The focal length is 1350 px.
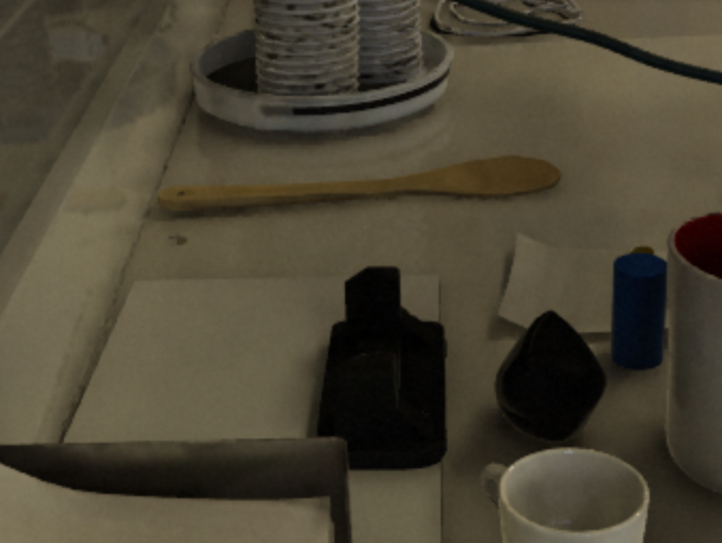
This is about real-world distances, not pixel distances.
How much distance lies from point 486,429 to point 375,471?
0.07 metres

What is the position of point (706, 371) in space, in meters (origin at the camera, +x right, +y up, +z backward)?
(0.161, -0.047, -0.635)

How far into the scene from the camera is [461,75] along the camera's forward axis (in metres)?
1.26

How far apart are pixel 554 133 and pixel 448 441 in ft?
1.53

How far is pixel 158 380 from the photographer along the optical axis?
2.504 feet

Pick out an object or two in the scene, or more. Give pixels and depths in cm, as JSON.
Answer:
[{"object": "black block", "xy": [392, 403], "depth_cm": 67.2}]

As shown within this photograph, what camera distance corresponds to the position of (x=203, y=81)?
45.50 inches

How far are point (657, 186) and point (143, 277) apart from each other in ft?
1.25

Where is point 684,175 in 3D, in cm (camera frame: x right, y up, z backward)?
(24.2, 7.2, -101.6)

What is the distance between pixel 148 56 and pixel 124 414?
0.39m

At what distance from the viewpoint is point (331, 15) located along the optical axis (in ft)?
3.61

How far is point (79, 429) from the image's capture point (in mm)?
720

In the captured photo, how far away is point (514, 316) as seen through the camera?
2.655 ft

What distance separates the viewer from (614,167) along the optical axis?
1.04 m

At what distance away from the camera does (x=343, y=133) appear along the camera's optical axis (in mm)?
1132
